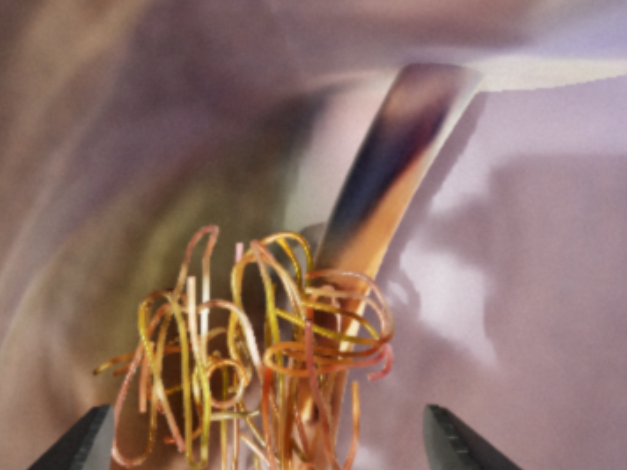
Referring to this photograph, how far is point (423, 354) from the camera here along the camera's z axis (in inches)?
9.72

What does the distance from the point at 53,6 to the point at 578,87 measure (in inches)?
4.24

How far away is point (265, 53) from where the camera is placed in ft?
0.632

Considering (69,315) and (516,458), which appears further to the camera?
(69,315)

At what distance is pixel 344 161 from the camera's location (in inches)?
9.71

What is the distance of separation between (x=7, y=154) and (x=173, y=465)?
11.3cm

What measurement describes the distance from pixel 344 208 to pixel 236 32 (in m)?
0.053

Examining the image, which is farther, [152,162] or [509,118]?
[152,162]

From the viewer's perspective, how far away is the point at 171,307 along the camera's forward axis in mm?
201

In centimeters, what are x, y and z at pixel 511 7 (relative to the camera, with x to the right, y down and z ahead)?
(3.4, -3.9, 13.1)

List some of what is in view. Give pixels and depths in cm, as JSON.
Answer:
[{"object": "bent copper wire", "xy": [388, 354], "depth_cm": 20.5}, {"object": "narrow curved strip", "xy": [374, 168], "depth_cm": 18.9}]

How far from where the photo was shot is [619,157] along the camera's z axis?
162 millimetres

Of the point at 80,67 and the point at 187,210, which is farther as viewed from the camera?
the point at 187,210

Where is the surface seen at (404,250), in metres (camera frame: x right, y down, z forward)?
(0.029, 0.005, 0.247)

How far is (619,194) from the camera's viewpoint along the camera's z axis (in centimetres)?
16.3

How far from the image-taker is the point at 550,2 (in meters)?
0.126

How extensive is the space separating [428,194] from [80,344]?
0.400ft

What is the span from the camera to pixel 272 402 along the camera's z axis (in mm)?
196
